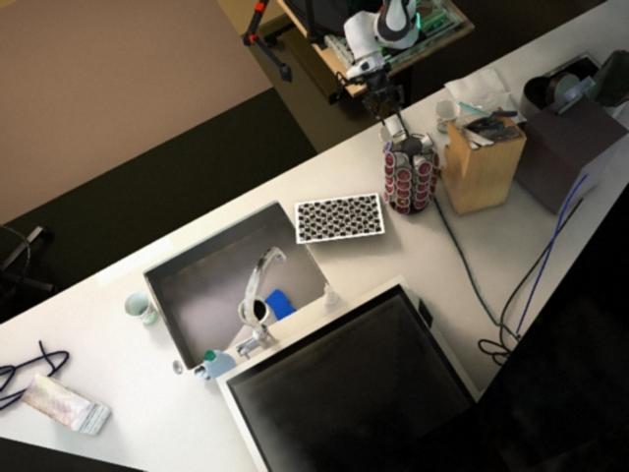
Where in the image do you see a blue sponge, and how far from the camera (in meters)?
(274, 302), 2.315 meters

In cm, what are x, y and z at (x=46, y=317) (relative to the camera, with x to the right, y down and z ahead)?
(-93.3, 28.2, 222.1)

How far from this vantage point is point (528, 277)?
6.852ft

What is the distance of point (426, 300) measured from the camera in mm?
2095

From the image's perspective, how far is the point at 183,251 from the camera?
228.2 centimetres

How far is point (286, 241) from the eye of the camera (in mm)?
2426

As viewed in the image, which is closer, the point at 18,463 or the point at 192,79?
the point at 18,463

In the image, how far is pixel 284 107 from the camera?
354.3cm

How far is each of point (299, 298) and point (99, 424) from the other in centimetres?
78.8

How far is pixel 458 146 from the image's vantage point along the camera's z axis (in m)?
1.95

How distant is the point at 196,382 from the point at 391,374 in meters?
0.63

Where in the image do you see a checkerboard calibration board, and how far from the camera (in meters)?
(318, 225), 2.201 meters

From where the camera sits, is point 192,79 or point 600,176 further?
point 192,79

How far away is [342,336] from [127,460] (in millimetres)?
775

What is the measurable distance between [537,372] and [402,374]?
2.699 feet

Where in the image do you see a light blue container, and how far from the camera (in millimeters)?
[221,362], 1915 millimeters

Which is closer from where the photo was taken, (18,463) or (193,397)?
(18,463)

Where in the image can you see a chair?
(27, 244)

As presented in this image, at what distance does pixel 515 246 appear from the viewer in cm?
213.9

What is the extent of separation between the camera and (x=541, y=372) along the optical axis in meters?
1.19

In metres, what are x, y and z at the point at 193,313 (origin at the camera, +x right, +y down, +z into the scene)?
(-0.447, 0.284, 2.347)
